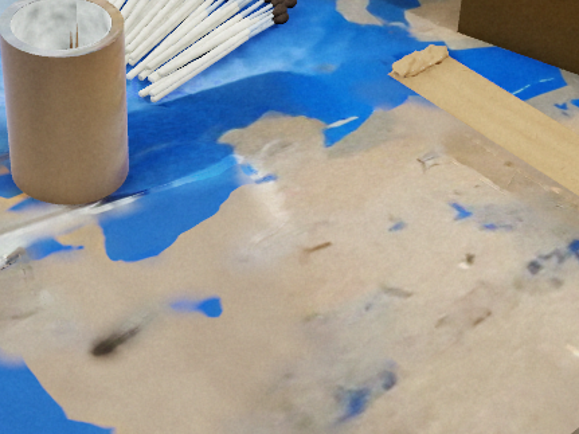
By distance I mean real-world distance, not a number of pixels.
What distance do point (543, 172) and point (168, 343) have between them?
0.380 metres

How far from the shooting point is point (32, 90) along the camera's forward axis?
113.9cm

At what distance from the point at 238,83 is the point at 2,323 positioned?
364 mm

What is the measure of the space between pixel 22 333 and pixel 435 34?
0.553m

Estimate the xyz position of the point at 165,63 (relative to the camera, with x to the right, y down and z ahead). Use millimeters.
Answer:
(-116, -143, 1374)

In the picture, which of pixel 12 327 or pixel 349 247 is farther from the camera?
pixel 349 247

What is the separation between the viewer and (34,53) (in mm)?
1118

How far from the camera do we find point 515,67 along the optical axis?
1.395 meters

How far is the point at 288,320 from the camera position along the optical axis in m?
1.112

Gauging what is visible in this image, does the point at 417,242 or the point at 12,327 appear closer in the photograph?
the point at 12,327

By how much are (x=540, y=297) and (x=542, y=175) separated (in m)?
0.159

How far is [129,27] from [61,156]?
261 millimetres

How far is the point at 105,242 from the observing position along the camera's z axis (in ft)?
3.848

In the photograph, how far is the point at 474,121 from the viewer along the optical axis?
4.333 feet

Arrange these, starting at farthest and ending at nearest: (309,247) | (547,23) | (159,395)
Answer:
(547,23) > (309,247) > (159,395)

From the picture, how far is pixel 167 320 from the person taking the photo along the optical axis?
1107mm

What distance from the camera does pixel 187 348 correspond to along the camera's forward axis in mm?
1085

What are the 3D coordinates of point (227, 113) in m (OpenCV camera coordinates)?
(-0.055, -0.093, 1.316)

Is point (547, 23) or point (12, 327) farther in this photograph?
point (547, 23)

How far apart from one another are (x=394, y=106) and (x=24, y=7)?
0.354m

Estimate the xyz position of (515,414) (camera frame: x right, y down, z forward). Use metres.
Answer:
(0.161, 0.141, 1.046)

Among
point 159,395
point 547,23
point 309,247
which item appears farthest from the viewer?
point 547,23

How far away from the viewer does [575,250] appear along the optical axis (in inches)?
46.80
